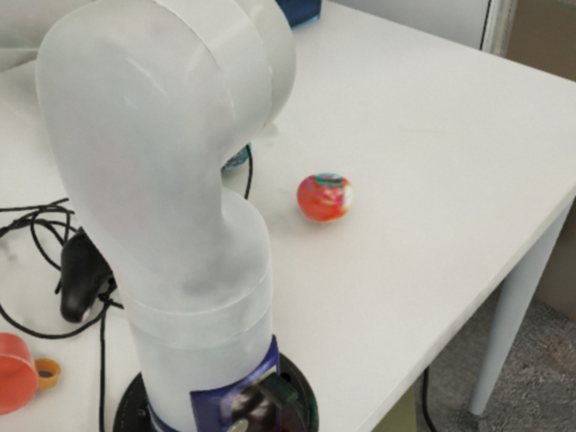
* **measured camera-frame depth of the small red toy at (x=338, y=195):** 65.5 cm
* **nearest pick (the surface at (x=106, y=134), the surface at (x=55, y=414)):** The surface at (x=106, y=134)
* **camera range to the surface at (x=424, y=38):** 104.7 cm
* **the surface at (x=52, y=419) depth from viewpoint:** 50.3 cm
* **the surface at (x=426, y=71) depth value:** 95.8 cm
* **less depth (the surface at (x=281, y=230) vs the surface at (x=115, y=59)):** The surface at (x=115, y=59)
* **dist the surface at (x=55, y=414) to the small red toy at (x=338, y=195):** 33.7 cm
